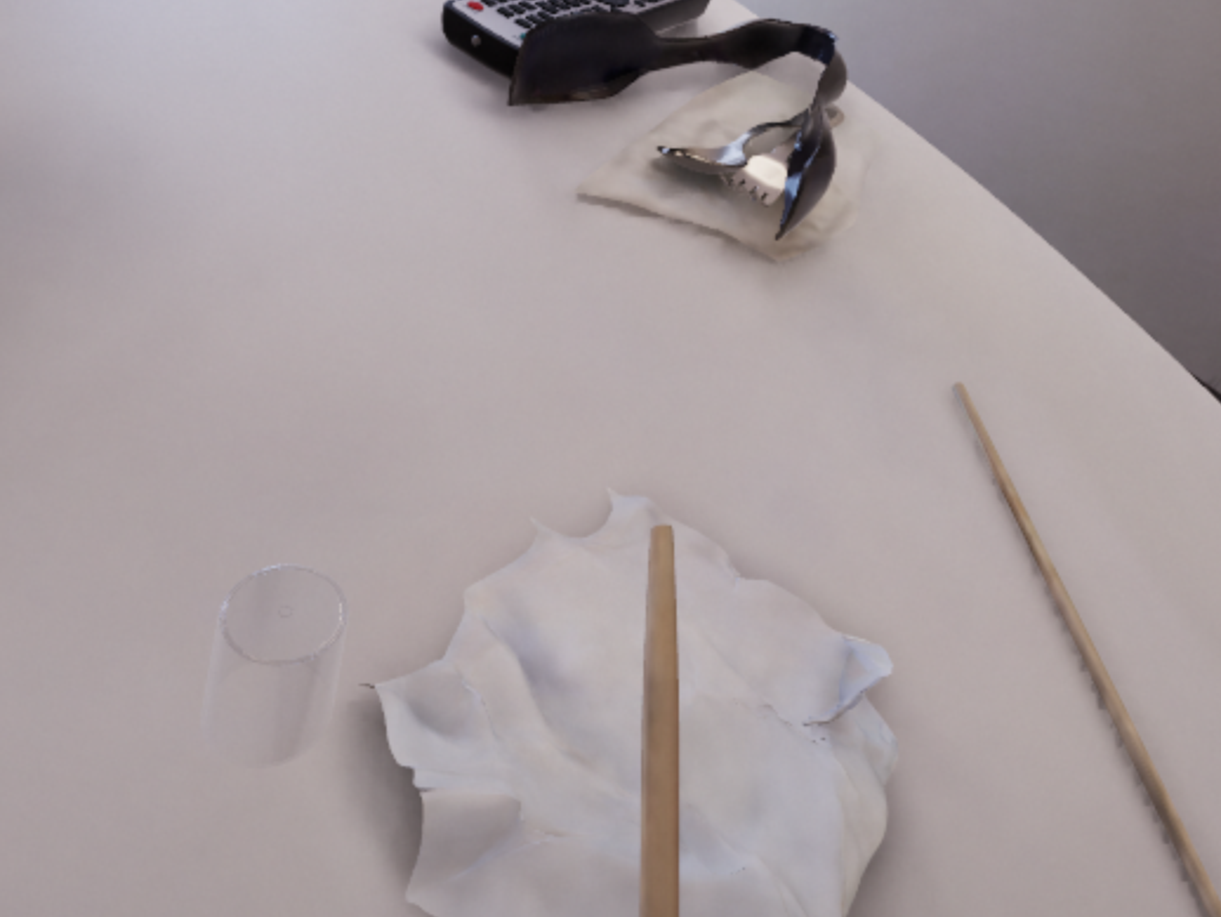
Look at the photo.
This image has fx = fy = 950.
approx. length of the clear cylinder: 0.042 m
the clear cylinder range from camera: 0.169 m
gripper opening for the clear cylinder: 0.023 m
